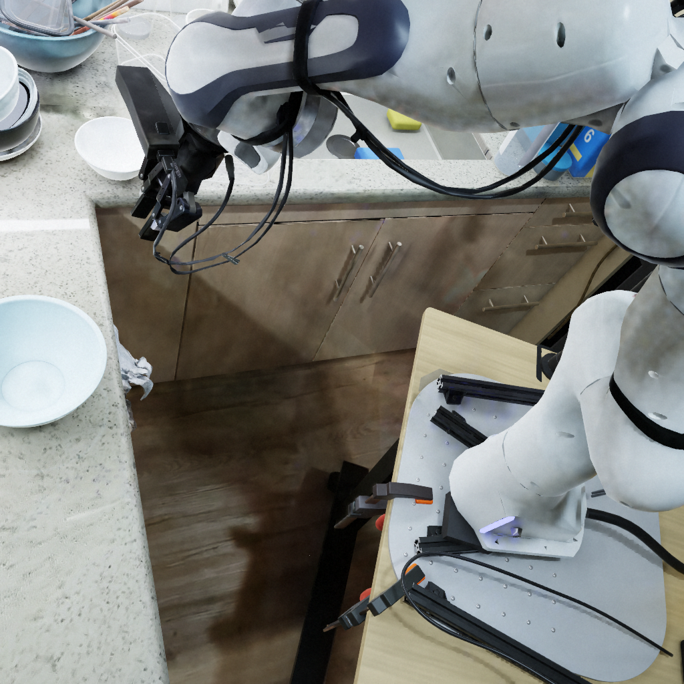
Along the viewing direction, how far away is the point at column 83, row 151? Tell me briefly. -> Roughly 1.01 metres from the viewpoint.
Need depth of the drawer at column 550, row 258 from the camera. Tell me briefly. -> 1.76 metres from the camera.
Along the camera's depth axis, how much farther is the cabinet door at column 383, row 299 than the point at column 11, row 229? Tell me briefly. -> 0.73 metres.
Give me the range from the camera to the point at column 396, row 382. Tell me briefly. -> Approximately 2.06 metres.
